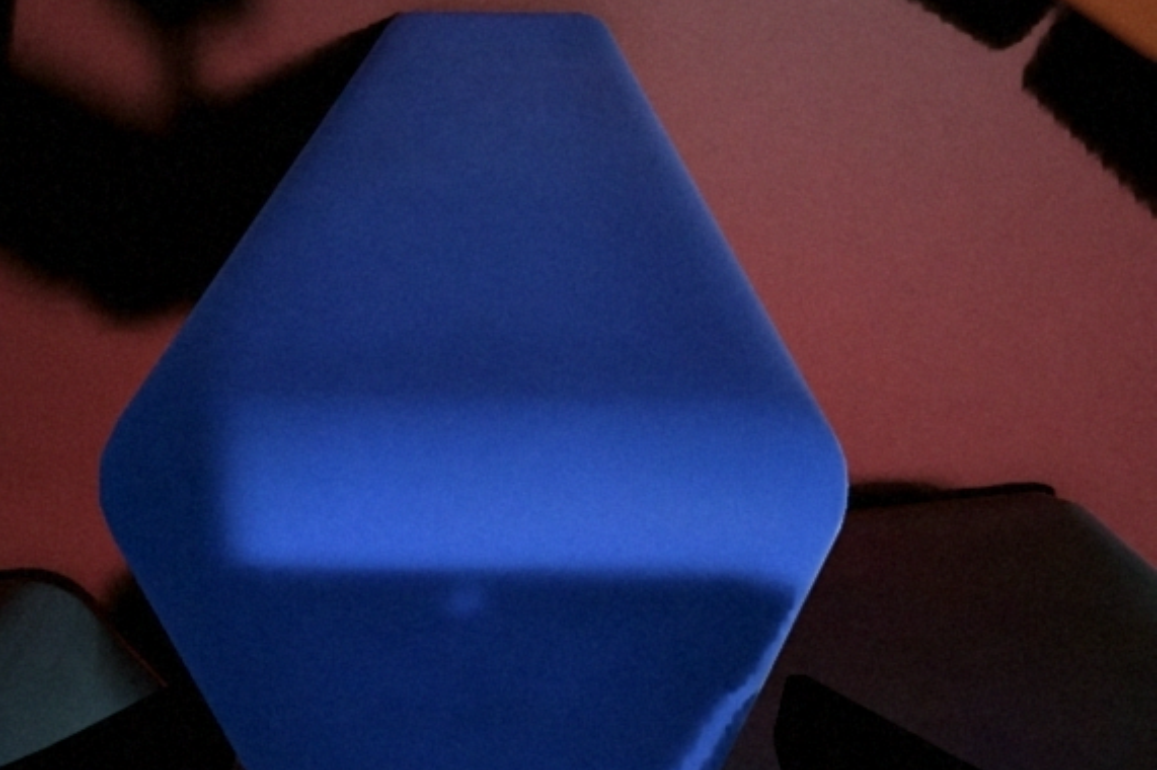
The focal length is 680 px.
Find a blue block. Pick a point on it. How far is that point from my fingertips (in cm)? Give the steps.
Where the fingertips would meet: at (509, 698), depth ~ 11.3 cm
Blue block: at (483, 631), depth ~ 7.0 cm
Ahead = object depth - fingertip depth = 7.0 - 11.3 = -4.3 cm
Right of the fingertips ~ -0.3 cm
Down from the fingertips ~ -2.0 cm
Straight-line distance = sqrt(ahead**2 + right**2 + down**2) = sqrt((-4.3)**2 + (-0.3)**2 + (-2.0)**2) = 4.8 cm
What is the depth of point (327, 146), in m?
0.116
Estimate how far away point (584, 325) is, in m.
0.073
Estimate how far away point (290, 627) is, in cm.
6.9
